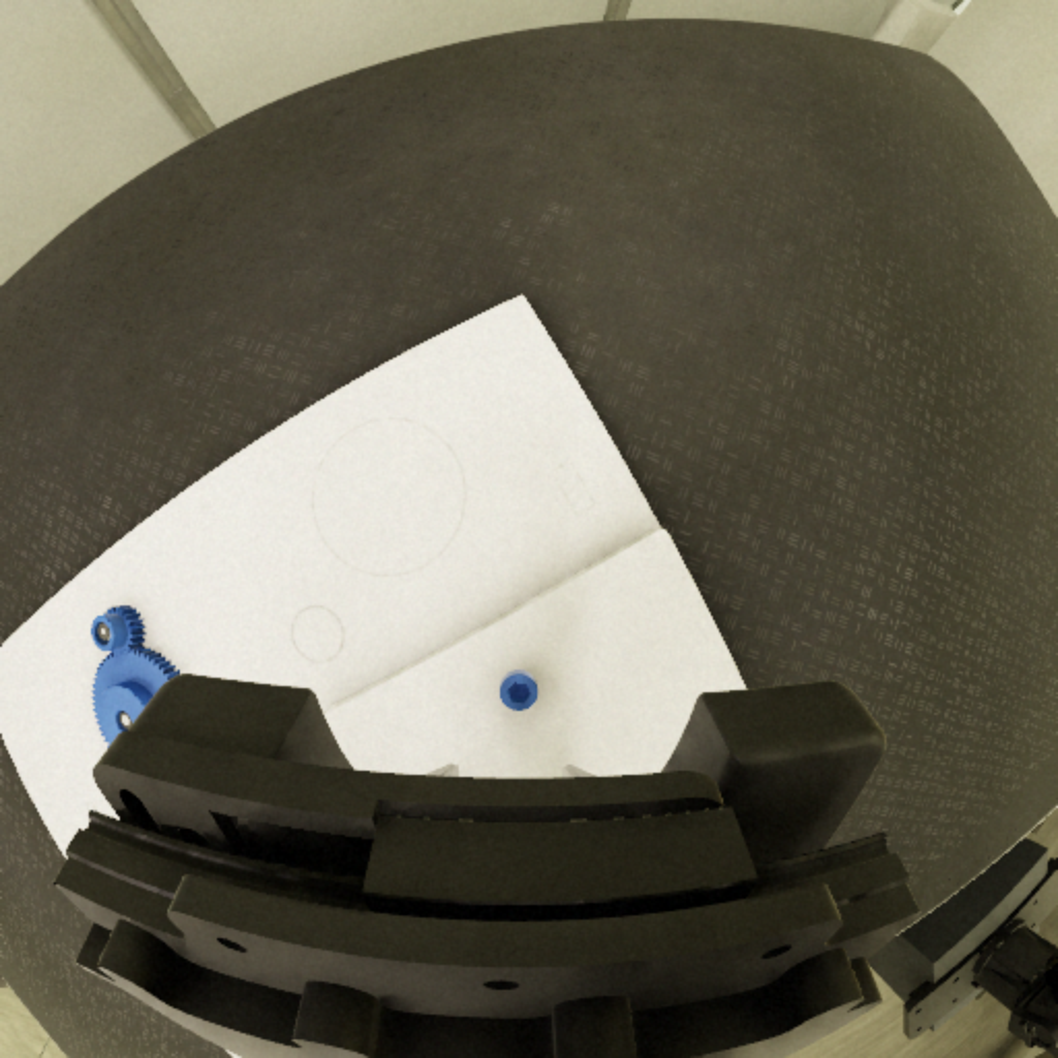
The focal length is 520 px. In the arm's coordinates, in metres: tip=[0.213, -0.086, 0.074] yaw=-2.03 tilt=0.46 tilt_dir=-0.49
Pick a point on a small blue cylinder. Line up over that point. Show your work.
Small blue cylinder: at (513, 687)
Spot straight below the gripper: (510, 741)
Error right in the image: about 0.001 m
Error up in the image: about 0.024 m
Image right, in the arm's axes = (cos(yaw), sin(yaw)) = (cos(-2.03), sin(-2.03)) = (-0.443, -0.896)
Image up, in the arm's axes = (-sin(yaw), cos(yaw)) = (0.896, -0.443)
Move = error right * image right + error up * image up = 0.001 * (-0.443, -0.896) + 0.024 * (0.896, -0.443) = (0.021, -0.012) m
New position = tip + move = (0.213, -0.086) + (0.021, -0.012) = (0.234, -0.098) m
Distance to move = sqrt(0.021^2 + (-0.012)^2) = 0.024 m
Lined up before moving (within 0.02 m)? 0.024 >= 0.02, so no
